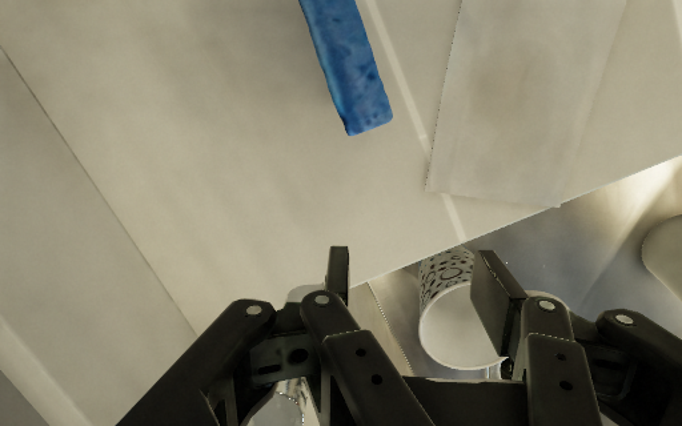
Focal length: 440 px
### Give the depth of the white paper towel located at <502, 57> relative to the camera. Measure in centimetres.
23.2 centimetres

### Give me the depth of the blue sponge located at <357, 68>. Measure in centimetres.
16.3 centimetres

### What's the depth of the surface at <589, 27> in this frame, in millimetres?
226 millimetres

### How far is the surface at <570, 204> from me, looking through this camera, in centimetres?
43.6 centimetres

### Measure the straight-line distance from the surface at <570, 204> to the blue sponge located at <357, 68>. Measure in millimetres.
356 millimetres

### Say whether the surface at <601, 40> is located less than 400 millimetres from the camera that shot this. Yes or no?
Yes

